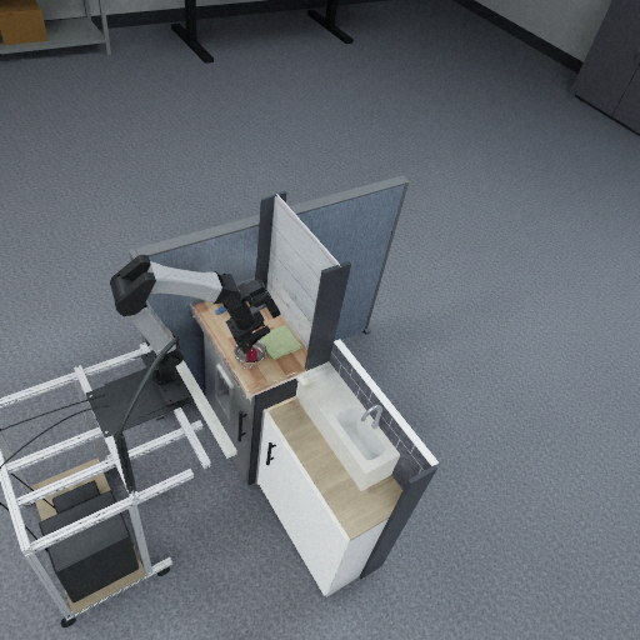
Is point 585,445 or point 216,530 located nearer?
point 216,530

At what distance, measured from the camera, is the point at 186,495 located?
208.7cm

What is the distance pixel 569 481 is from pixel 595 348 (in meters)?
0.820

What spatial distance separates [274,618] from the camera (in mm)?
1852

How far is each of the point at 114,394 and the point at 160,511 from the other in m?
0.617

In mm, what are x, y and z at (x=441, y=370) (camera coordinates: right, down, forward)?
(554, 230, 2636)

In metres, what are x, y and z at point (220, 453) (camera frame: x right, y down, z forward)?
(-0.380, 0.509, 2.217)

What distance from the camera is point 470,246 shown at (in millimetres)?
3278

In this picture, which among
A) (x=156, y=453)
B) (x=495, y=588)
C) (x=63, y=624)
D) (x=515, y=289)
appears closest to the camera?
(x=63, y=624)

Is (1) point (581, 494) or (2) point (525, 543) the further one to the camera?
(1) point (581, 494)

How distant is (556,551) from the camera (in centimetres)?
212.3

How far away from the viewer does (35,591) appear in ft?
5.954

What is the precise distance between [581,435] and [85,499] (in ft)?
6.512

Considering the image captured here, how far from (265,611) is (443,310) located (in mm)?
1635

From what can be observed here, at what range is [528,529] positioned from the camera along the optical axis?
216.8 cm

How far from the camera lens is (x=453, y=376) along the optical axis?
2619 mm

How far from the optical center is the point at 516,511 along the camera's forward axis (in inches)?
87.01
